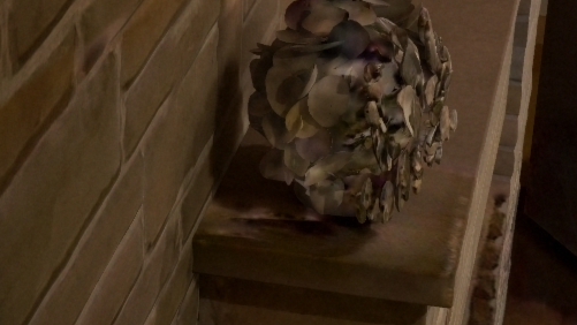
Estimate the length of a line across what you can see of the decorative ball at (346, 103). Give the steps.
Actual size ≈ 19.1 cm
Opposite edges: (248, 101), (447, 106)
Size in the image = sqrt((447 - 248)^2 + (106 - 101)^2) = 199 px
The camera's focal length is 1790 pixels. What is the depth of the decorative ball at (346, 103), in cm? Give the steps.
Distance from the camera = focal length * actual size / size in the image = 1790 * 19.1 / 199 = 171.8 cm
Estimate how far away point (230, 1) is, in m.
1.76
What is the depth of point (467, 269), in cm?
249.4
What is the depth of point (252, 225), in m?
1.75
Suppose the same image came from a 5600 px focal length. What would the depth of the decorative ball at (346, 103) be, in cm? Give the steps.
Distance from the camera = focal length * actual size / size in the image = 5600 * 19.1 / 199 = 537.5 cm
